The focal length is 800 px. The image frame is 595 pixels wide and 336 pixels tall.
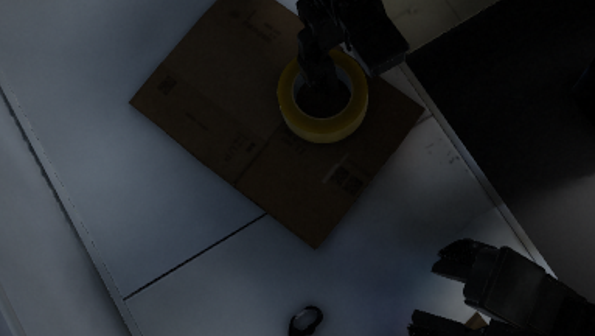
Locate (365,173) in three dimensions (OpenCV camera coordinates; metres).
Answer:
(0.091, 0.007, 1.058)

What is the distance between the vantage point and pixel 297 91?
108.8cm

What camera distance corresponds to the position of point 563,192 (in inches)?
51.88

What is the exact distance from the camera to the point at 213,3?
113.8cm

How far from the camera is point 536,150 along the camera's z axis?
133.9 cm

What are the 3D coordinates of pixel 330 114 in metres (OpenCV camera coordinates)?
(0.044, -0.073, 1.083)

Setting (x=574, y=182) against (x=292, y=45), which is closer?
(x=292, y=45)

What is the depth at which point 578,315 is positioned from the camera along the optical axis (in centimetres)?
58.5

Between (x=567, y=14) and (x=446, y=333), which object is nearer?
(x=446, y=333)

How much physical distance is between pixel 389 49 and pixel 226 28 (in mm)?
369

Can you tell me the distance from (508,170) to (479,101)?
129 millimetres

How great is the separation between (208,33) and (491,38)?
1.769 ft

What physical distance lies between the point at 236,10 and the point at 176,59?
0.11m

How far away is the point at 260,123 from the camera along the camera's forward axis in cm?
108.7

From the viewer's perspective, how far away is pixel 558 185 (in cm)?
132.1

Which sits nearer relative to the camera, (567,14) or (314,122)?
(314,122)

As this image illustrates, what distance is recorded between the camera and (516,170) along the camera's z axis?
1333 millimetres
